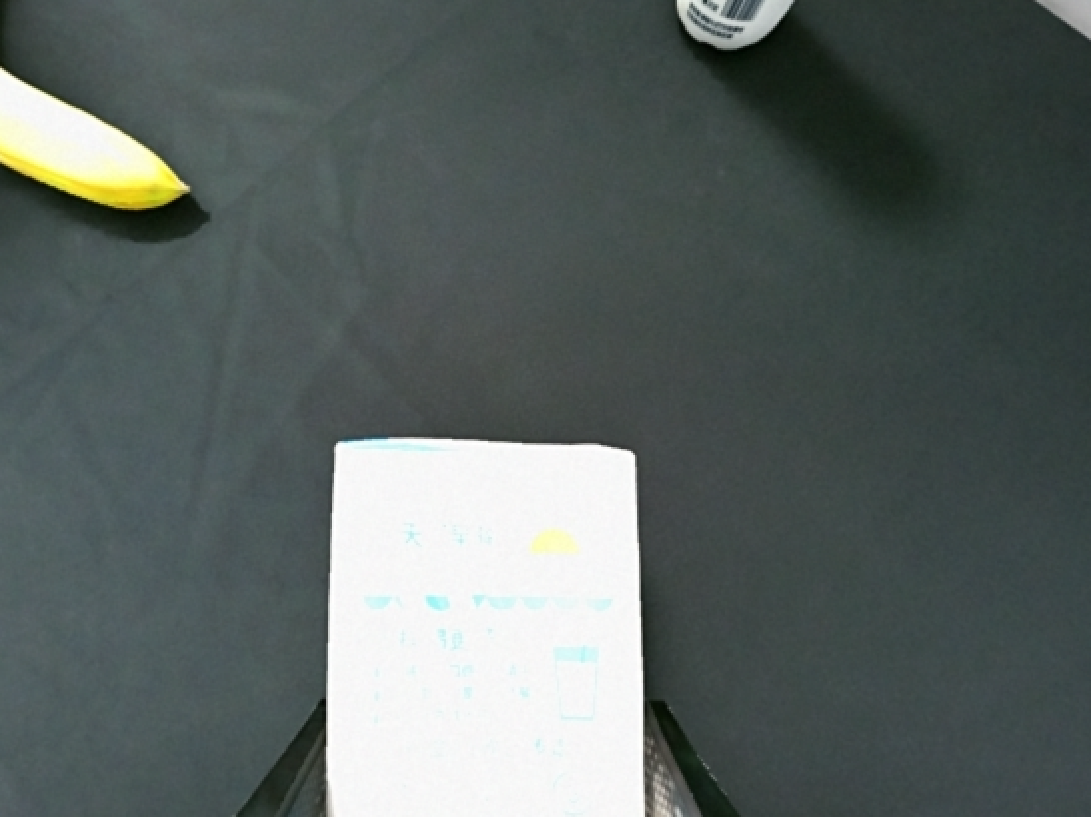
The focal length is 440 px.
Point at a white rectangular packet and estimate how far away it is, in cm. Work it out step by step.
Pixel: (464, 700)
Edge pixels: (329, 655), (640, 655)
Span in pixels = 640 − 329 = 311 px
True span ≈ 6.2 cm
Distance = focal length × true span / span in pixels = 440 × 6.2 / 311 = 8.8 cm
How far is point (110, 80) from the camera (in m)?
0.214
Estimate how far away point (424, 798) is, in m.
0.087
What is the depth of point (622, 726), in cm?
8.8
